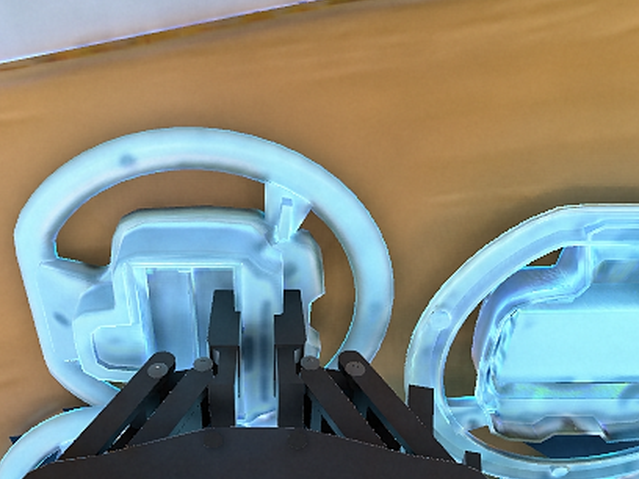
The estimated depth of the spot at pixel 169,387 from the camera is 13.8 centimeters.
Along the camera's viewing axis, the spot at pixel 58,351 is 17.2 centimeters out.
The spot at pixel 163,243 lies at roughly 14.4 centimeters from the camera.
